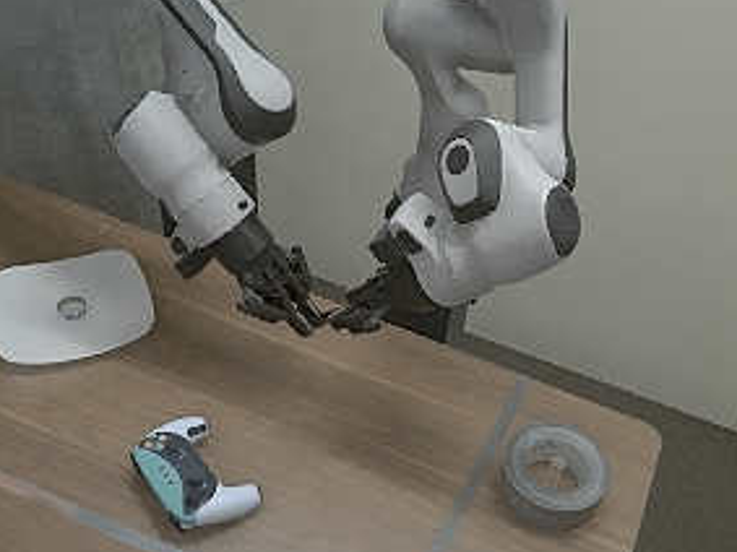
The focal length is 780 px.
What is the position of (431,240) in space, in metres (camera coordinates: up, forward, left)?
(0.038, 0.845, -0.069)

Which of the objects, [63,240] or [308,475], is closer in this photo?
[308,475]

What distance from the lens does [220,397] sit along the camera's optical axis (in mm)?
1089

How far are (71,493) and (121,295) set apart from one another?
0.340m

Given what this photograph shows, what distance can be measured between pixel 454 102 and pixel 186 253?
48.2cm

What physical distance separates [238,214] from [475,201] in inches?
12.51

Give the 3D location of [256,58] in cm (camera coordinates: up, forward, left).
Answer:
(25.2, 94.7, 12.7)

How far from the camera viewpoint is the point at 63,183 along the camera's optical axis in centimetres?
202.8

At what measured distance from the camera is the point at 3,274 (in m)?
1.211

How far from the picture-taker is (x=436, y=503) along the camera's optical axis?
0.974 m

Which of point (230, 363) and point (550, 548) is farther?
point (230, 363)

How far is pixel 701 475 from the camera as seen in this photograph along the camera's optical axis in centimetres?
206.9

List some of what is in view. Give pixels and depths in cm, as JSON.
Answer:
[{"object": "gray tape roll", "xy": [522, 498], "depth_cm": 93.7}, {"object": "white square plate", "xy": [97, 282], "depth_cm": 123.5}]

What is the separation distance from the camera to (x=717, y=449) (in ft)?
7.020

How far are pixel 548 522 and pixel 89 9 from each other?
159.6 cm

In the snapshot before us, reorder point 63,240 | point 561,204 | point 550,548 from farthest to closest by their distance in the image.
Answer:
point 63,240 → point 550,548 → point 561,204

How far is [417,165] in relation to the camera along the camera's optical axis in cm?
134.1

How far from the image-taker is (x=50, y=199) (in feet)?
4.575
